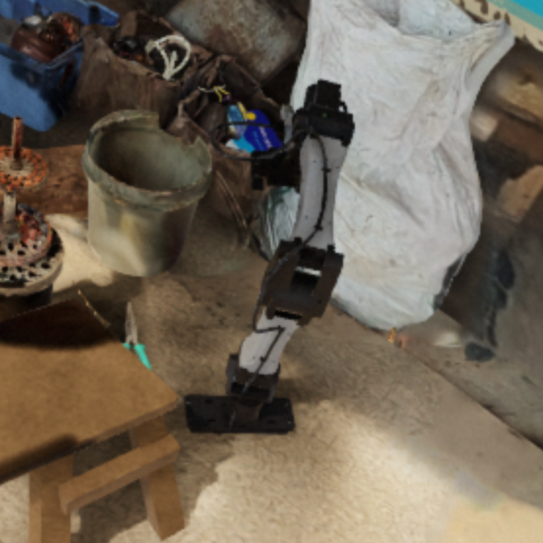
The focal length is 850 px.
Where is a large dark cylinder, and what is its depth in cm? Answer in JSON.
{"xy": [34, 279], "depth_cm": 127.9}
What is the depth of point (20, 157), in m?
1.66
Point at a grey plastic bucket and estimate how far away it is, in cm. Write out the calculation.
Pixel: (159, 198)
Endpoints: (147, 111), (147, 275)
Size in pixels = 275 − 111 = 164 px
Physical size ≈ 31.7 cm
Distance = focal length × physical size / size in pixels = 850 × 31.7 / 164 = 164.3 cm
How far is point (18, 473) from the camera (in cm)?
106.3
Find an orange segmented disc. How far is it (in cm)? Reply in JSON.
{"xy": [24, 175], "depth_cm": 167.0}
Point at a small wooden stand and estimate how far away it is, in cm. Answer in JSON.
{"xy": [57, 398], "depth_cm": 113.3}
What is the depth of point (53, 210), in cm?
173.7
